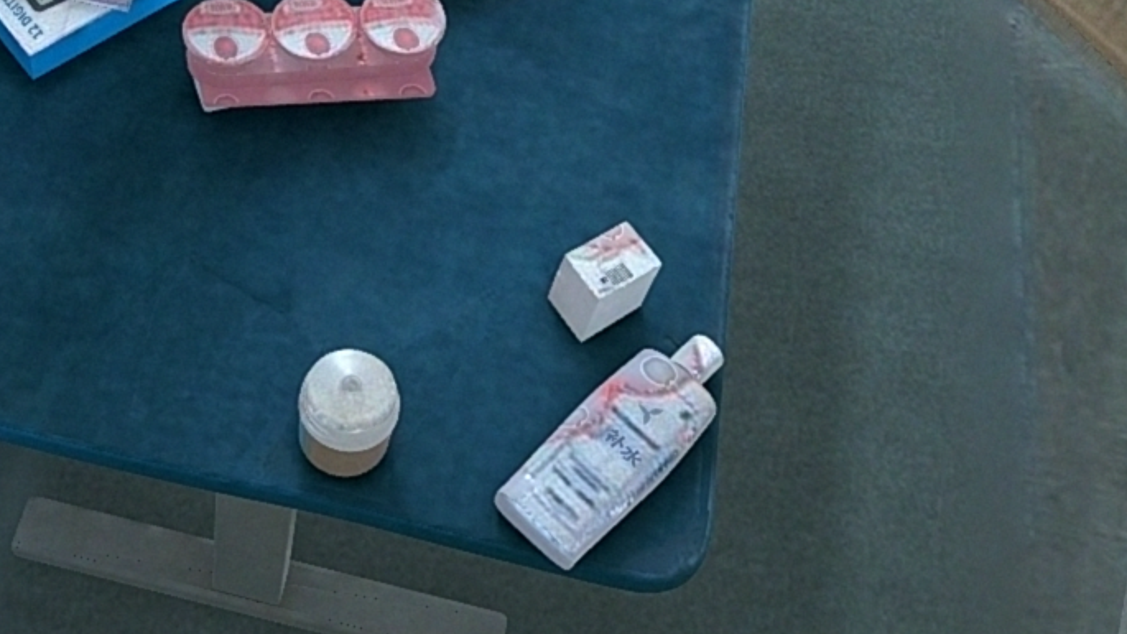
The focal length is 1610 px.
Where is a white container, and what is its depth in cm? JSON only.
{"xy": [663, 399], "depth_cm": 120.4}
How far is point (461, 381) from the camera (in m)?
1.238
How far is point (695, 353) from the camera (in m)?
1.231
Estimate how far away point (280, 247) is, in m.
1.295
